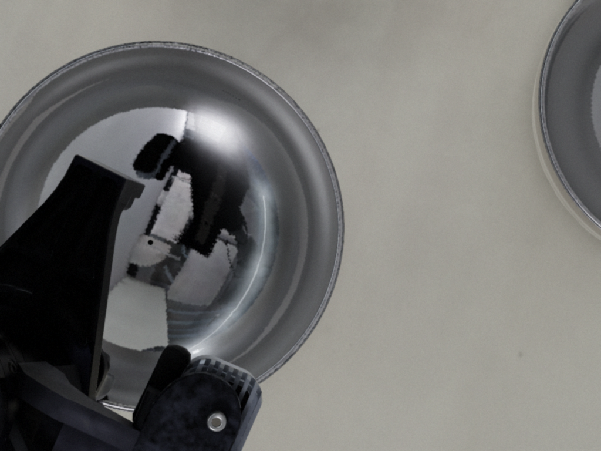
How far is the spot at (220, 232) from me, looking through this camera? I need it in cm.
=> 64.0 cm
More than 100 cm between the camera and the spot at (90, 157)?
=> no
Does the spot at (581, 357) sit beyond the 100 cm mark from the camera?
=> no
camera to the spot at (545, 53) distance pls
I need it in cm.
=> 66.4 cm
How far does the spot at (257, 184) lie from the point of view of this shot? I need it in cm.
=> 63.5 cm
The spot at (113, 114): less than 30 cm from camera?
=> no
